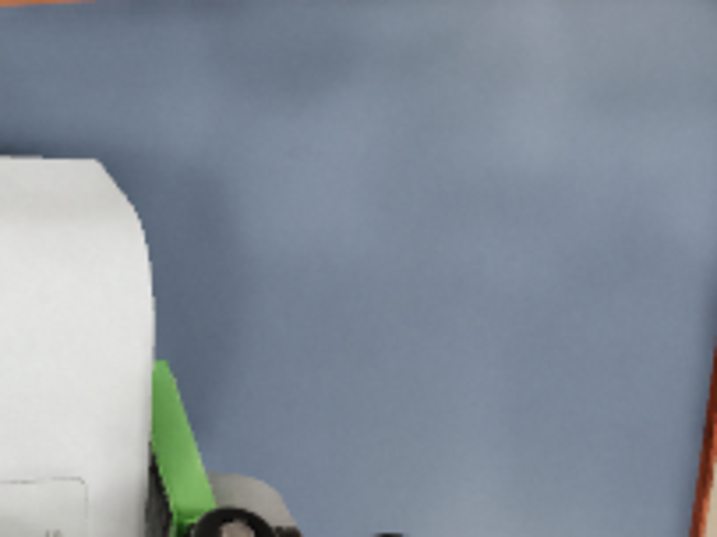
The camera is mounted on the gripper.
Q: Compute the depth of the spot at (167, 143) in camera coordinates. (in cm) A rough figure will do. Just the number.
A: 19
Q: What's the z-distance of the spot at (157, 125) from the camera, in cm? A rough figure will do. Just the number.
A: 18
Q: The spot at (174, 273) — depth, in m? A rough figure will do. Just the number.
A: 0.20
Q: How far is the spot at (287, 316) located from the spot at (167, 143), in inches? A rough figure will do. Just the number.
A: 2
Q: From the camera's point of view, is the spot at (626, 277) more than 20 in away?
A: no
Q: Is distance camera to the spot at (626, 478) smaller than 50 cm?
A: yes
